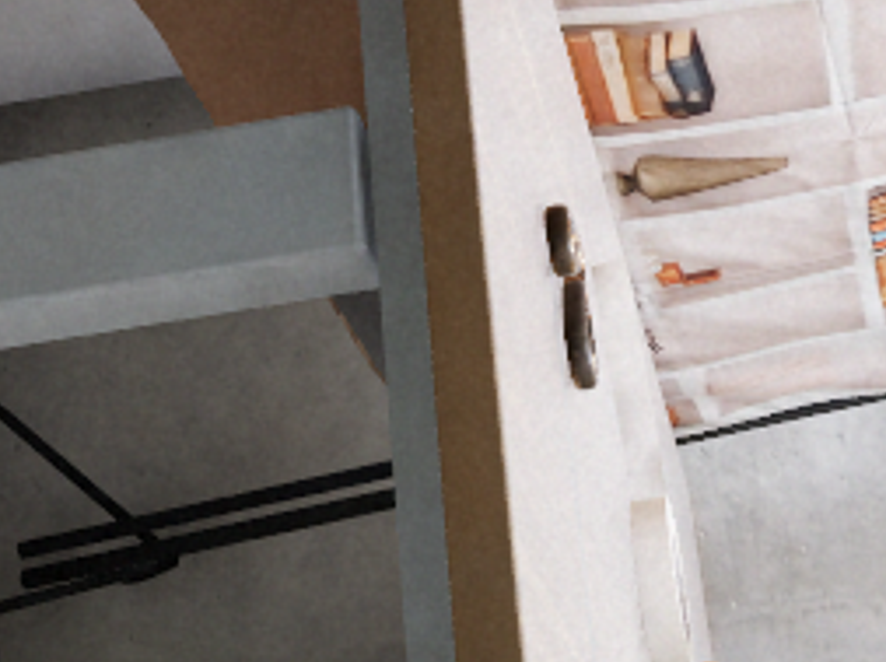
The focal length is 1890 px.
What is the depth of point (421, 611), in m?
0.700
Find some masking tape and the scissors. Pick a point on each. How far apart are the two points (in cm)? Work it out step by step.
Masking tape: at (656, 541), depth ≈ 119.8 cm
Scissors: at (565, 267), depth ≈ 92.3 cm
Difference in the image plane ≈ 17.8 cm
Depth difference = 119.8 − 92.3 = 27.5 cm
Total distance = √(difference in the image plane² + depth difference²) = √(17.8² + 27.5²) = 32.8 cm
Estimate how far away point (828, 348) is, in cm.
195.4
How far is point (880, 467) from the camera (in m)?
2.208
